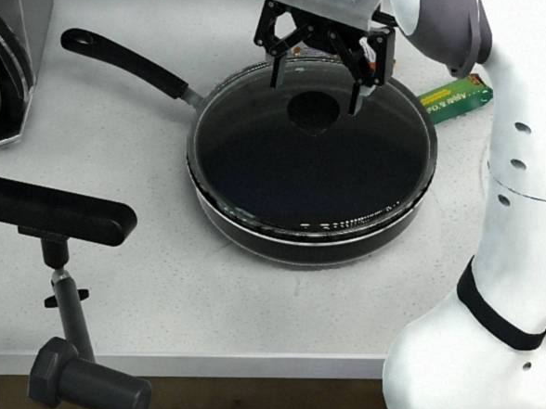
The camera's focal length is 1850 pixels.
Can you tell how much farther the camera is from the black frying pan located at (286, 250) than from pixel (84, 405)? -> 0.49 metres
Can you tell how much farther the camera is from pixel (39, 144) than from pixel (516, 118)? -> 0.79 metres
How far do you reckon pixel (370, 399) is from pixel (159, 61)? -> 0.50 metres
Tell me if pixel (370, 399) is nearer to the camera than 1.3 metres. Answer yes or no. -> No
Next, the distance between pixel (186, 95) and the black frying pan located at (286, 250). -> 0.24 metres
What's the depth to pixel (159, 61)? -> 2.24 metres
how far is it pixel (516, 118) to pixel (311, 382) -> 0.73 metres
